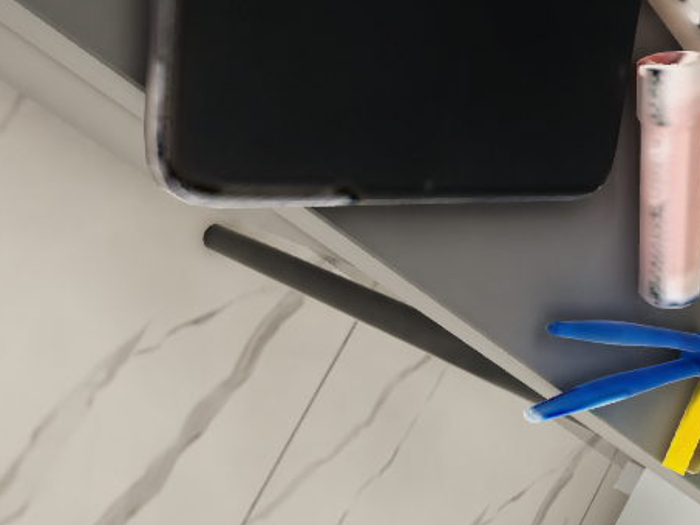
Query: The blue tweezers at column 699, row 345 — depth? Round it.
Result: ~14 in
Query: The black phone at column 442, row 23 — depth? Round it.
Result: ~9 in
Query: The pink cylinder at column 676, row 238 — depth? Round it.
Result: ~12 in
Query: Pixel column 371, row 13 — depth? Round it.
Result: ~9 in
